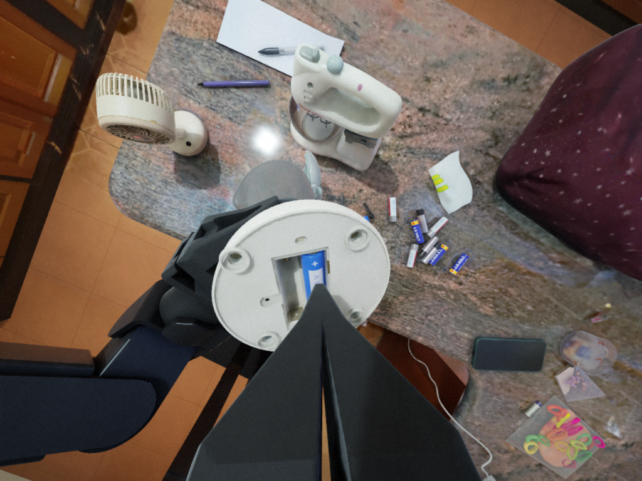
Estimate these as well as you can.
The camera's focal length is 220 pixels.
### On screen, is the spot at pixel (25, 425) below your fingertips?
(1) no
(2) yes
2

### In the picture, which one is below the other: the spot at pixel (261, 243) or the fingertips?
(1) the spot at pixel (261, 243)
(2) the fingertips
2

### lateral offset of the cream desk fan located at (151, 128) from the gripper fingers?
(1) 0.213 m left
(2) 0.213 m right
1

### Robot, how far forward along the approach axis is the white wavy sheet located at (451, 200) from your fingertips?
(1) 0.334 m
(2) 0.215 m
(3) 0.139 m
1

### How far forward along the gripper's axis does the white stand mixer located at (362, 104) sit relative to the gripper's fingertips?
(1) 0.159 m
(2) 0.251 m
2

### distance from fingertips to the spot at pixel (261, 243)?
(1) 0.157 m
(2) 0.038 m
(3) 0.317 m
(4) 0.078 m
2

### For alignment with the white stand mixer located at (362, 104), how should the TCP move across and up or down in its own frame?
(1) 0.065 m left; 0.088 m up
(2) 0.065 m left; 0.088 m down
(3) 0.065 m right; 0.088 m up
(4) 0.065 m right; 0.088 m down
3

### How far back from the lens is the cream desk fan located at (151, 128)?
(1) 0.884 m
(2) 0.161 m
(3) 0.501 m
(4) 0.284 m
4

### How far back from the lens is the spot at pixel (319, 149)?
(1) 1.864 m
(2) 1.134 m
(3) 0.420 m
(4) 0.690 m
3

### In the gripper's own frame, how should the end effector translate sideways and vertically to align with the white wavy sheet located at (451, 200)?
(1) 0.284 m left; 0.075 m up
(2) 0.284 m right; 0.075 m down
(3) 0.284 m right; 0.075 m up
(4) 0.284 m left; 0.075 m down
2

